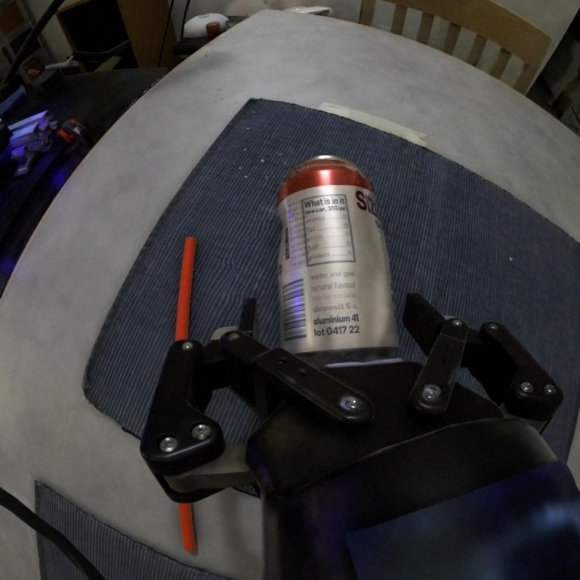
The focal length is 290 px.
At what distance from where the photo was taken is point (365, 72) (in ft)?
0.972

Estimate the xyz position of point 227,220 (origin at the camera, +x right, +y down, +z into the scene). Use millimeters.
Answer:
(-48, -53, 212)

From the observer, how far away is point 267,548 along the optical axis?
0.041m

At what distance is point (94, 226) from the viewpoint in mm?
215

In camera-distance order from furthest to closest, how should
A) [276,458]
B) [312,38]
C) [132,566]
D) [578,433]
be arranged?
[312,38], [578,433], [132,566], [276,458]

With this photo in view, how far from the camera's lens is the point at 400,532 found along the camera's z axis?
23 millimetres

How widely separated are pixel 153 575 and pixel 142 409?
143 millimetres

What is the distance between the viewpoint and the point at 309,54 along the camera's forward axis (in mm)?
308

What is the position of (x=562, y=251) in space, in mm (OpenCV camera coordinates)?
(304, -43, 217)

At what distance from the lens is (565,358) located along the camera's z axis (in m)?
0.181

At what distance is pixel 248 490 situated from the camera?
153 millimetres

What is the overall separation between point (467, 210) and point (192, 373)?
10.13 inches

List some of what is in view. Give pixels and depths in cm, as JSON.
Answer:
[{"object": "red orange tube", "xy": [186, 264], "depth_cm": 19.2}]

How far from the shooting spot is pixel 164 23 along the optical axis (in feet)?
3.353

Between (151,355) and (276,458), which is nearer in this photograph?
(276,458)

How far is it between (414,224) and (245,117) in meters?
0.192

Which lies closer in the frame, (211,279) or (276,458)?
(276,458)

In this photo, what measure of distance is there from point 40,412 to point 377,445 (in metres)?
0.259
